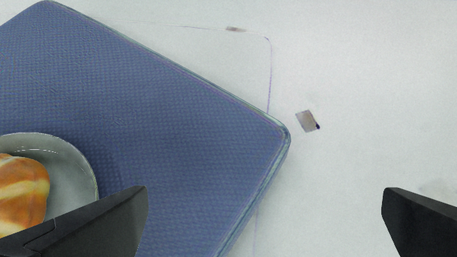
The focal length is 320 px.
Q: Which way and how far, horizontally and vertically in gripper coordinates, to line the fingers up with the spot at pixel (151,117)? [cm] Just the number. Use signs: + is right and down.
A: (-10.8, +2.8)
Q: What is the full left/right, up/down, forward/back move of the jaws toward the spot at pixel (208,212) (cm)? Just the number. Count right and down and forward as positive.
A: (-3.8, +10.4, +17.6)
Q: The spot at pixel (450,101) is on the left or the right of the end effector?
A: right
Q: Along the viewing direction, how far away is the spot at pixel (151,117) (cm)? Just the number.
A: 36.1
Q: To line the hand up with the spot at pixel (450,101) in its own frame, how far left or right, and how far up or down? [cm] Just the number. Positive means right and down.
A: (+26.6, +2.2)
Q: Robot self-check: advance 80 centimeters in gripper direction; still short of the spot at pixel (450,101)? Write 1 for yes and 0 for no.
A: 0
